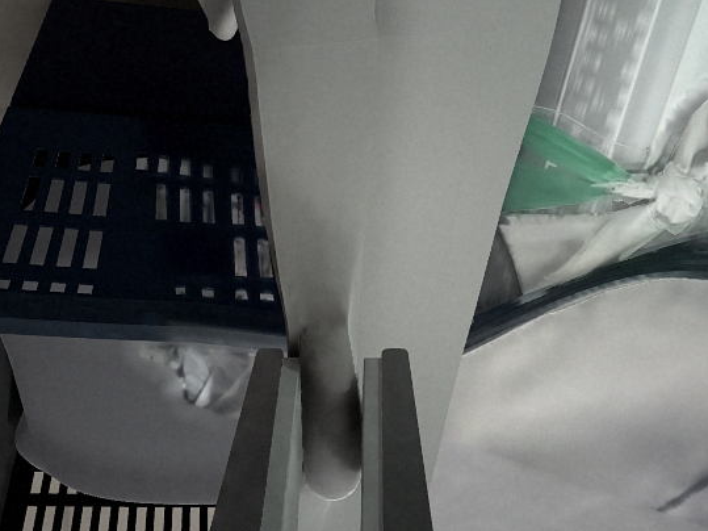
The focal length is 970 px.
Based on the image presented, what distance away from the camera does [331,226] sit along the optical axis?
0.161 meters

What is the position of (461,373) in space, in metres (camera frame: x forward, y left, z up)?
(0.377, -0.042, -0.042)

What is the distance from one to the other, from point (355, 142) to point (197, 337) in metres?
0.459

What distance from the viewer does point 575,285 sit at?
0.368 meters

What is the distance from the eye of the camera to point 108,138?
2.663ft

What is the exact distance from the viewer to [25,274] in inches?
25.16

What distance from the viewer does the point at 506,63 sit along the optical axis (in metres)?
0.211

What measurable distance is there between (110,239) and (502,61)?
1.706 feet

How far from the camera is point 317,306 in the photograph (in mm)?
160

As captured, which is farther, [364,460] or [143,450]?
[143,450]

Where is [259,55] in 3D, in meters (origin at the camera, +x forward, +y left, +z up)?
(0.137, 0.013, 0.030)

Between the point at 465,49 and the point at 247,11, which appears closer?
the point at 247,11

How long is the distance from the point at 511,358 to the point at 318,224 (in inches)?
9.09

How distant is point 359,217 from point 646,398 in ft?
0.846

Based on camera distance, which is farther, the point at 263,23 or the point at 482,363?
the point at 482,363

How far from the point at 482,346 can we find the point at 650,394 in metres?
0.077

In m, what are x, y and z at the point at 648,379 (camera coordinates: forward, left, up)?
(0.387, -0.117, -0.045)

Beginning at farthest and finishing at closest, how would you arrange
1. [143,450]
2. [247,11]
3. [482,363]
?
[143,450], [482,363], [247,11]

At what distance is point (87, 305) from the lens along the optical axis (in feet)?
1.983

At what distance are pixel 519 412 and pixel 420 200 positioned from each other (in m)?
0.209

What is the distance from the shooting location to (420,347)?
8.70 inches

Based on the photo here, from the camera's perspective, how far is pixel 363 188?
0.173 metres

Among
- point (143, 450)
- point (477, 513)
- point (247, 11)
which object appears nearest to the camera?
point (247, 11)
